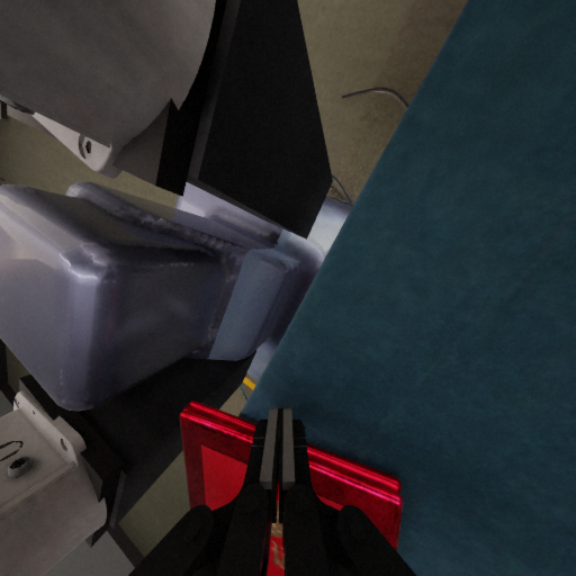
Of the point at (270, 485) and the point at (17, 290), the more distant from the viewpoint is the point at (17, 290).
From the camera's viewpoint, the farther of the point at (293, 470) and the point at (26, 500) is the point at (26, 500).
By my estimate, the point at (556, 169) is 6.4 centimeters from the camera.
Comparing the point at (414, 551) with the point at (149, 231), the object at greater depth is the point at (149, 231).
